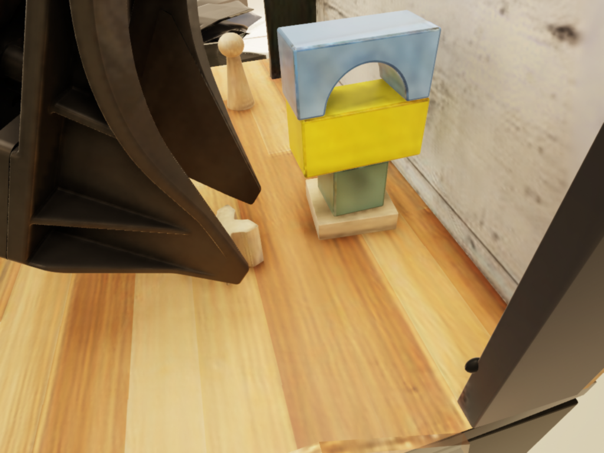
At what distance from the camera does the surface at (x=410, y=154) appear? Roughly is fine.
approx. 7 inches
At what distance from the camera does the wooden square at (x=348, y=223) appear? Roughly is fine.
approx. 8 inches
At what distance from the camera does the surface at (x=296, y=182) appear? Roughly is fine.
approx. 10 inches
